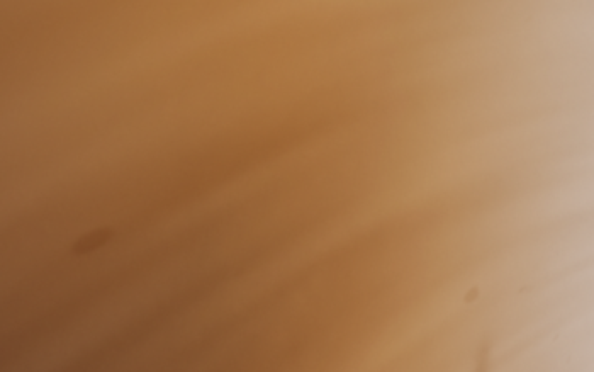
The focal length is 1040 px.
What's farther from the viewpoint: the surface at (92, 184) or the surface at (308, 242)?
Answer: the surface at (308, 242)
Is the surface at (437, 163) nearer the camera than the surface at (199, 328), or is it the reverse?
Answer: the surface at (199, 328)
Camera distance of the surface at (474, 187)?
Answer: around 5.6 inches
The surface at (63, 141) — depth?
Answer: around 3.3 inches
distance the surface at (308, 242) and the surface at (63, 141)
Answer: around 1.5 inches
